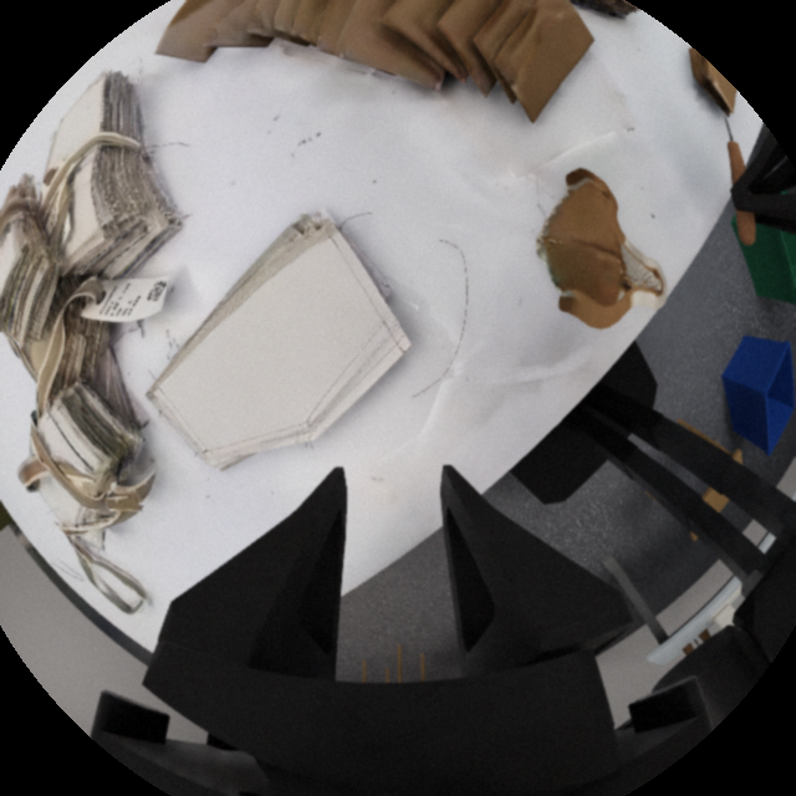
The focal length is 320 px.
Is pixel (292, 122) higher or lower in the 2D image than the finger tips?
higher
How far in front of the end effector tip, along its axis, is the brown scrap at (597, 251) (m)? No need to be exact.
about 0.11 metres
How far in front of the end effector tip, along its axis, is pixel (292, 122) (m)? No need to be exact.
about 0.13 metres
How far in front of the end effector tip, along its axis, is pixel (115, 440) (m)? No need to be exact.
about 0.06 metres
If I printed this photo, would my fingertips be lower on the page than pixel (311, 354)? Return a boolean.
true
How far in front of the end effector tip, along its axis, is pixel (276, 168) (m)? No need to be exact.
about 0.13 metres
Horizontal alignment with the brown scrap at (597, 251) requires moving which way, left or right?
right
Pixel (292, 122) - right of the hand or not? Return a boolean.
false
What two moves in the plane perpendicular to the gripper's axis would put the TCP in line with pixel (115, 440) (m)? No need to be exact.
0.22 metres left / 0.04 metres down
